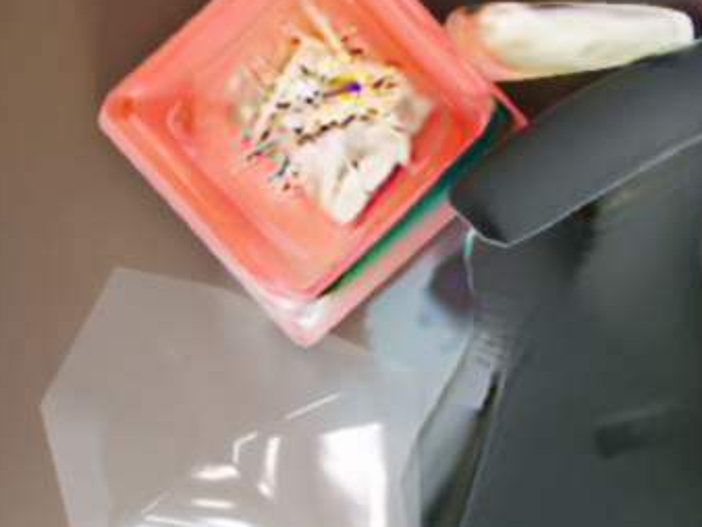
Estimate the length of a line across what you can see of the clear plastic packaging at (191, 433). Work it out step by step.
Real size ~ 13.1 cm
Opposite edges: (43, 398), (419, 488)
Size in pixels = sqrt((419 - 43)**2 + (488 - 398)**2) = 387 px
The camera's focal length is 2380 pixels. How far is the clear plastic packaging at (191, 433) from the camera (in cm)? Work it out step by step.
Distance from the camera = focal length * real size / size in pixels = 2380 * 13.1 / 387 = 80.6 cm
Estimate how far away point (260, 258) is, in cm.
76.1
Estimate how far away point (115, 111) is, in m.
0.76
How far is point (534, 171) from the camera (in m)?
0.76
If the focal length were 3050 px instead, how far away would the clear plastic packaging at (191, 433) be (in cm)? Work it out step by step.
Distance from the camera = focal length * real size / size in pixels = 3050 * 13.1 / 387 = 103.2 cm
